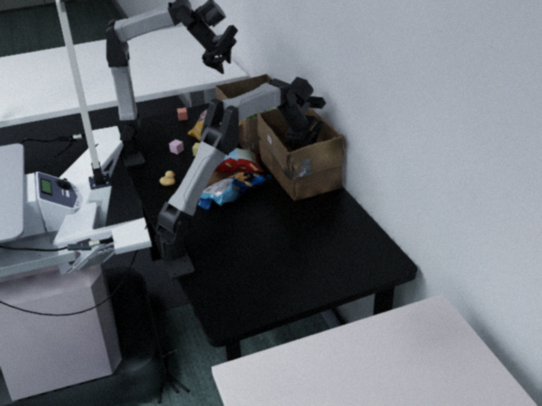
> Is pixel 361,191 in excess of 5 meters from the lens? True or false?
false
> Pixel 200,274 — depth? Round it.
Close to 1.8 meters.
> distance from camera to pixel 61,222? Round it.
1.9 meters or so.
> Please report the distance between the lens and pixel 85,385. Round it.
I'd estimate 2.1 meters.
